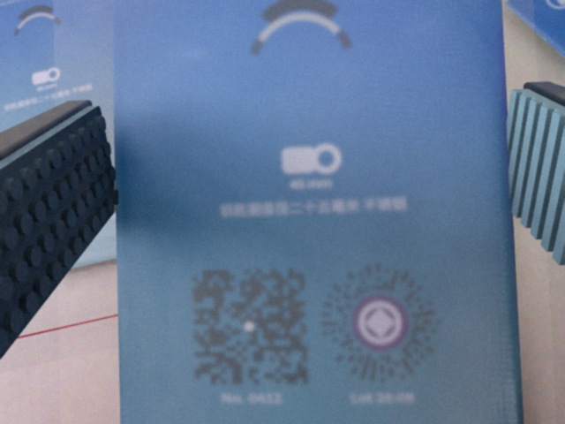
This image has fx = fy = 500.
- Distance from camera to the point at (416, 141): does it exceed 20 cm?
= Nope.
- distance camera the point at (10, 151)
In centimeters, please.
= 7.2
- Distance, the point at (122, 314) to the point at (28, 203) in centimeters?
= 3.9
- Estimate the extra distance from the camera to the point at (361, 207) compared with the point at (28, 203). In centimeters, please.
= 2.7
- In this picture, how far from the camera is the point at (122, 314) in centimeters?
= 10.4
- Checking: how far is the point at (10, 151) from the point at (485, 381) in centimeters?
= 9.2
